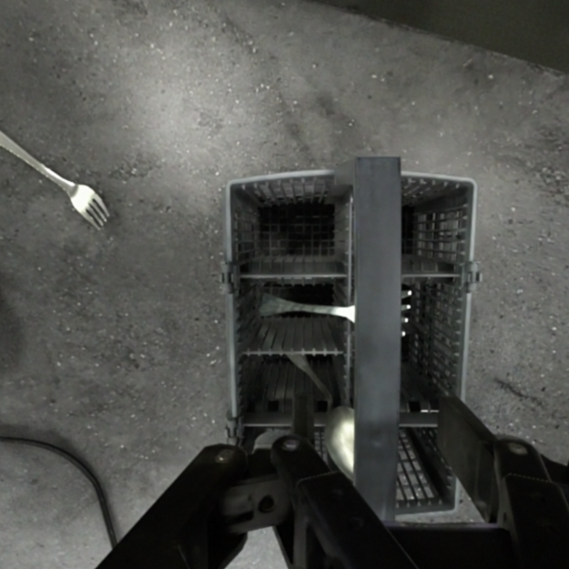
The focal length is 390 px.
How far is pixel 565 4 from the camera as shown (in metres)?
1.181

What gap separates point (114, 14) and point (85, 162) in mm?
123

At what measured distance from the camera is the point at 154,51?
0.343 m

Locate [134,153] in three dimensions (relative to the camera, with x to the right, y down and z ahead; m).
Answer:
(-0.131, -0.114, 0.354)

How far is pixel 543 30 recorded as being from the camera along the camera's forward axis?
3.913ft

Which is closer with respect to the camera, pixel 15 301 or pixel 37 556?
pixel 15 301

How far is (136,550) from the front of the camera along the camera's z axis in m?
0.075

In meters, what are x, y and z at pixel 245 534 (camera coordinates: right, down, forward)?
(-0.011, 0.070, 0.109)

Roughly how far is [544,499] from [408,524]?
0.098ft

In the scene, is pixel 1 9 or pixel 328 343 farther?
pixel 1 9

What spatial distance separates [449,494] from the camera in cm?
26.0

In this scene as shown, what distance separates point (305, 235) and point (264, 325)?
8.9 centimetres

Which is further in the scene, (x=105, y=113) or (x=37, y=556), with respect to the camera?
(x=37, y=556)

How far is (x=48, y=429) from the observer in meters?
0.390

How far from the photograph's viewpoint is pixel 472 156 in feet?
1.109

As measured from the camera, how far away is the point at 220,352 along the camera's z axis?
371 mm

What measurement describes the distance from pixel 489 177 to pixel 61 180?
374mm
